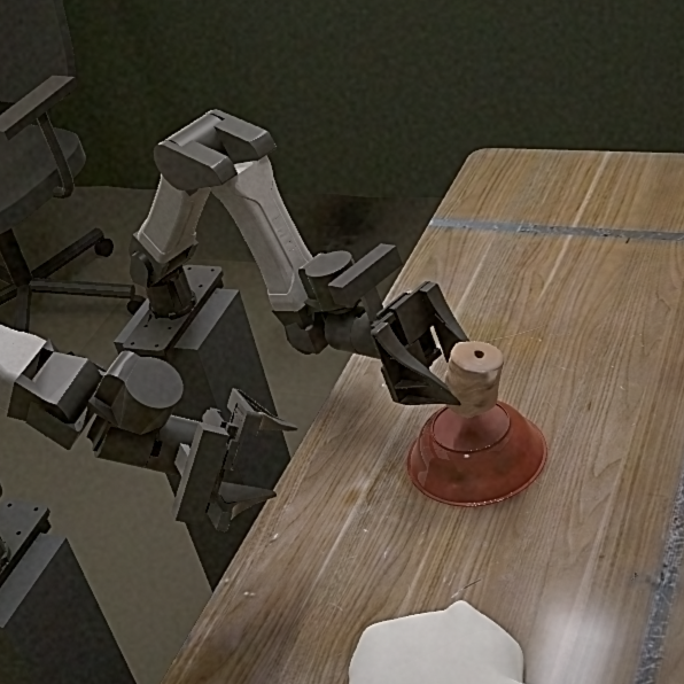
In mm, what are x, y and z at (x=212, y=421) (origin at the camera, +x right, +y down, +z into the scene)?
(-128, 79, 1267)

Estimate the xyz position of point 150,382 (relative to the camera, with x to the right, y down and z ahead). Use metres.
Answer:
(-0.177, 0.038, 1.179)

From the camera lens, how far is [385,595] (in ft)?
4.456

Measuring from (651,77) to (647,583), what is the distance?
2.099 meters

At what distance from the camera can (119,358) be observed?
1.186 m

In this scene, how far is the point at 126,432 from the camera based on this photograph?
1219 millimetres

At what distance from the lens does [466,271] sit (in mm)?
1797

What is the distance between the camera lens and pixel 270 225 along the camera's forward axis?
59.23 inches

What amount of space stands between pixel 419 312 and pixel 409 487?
0.205 metres

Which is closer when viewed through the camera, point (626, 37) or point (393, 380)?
point (393, 380)

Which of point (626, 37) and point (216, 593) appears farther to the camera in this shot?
point (626, 37)

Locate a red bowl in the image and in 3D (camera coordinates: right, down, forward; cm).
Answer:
(510, 441), at (19.0, 11.2, 143.9)

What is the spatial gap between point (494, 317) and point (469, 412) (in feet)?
1.058

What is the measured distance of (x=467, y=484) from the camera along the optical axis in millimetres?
1431

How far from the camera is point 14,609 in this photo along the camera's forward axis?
1454 millimetres

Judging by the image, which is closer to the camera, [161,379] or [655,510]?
[161,379]

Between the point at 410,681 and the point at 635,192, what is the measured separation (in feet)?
3.013

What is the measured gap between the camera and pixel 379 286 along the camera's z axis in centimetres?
333.9
